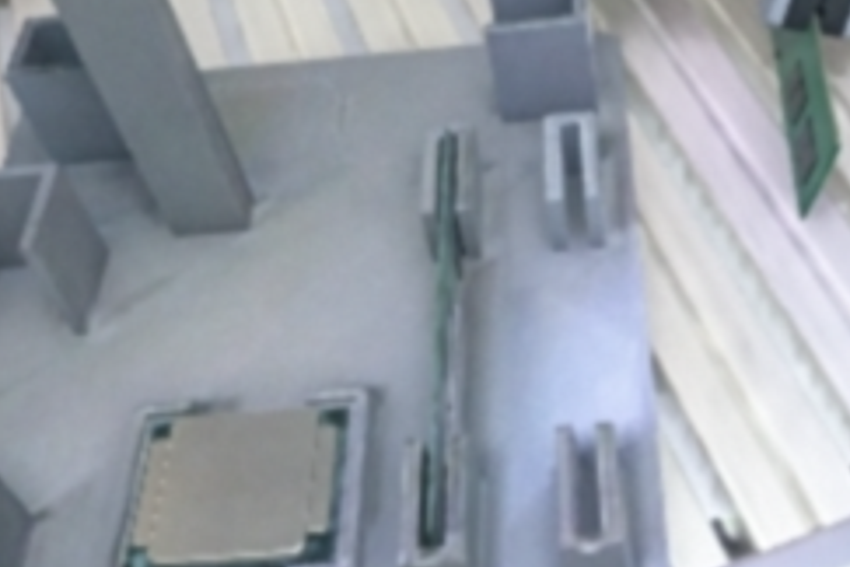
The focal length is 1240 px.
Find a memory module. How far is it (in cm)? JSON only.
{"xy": [806, 68], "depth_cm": 38.4}
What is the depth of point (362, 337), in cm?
35.3
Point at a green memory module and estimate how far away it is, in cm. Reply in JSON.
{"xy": [442, 344], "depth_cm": 32.0}
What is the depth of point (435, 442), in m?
0.298
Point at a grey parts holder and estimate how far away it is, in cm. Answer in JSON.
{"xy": [194, 250], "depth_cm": 38.0}
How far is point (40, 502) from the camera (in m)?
0.328
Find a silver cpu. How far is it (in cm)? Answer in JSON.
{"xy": [201, 505], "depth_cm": 30.9}
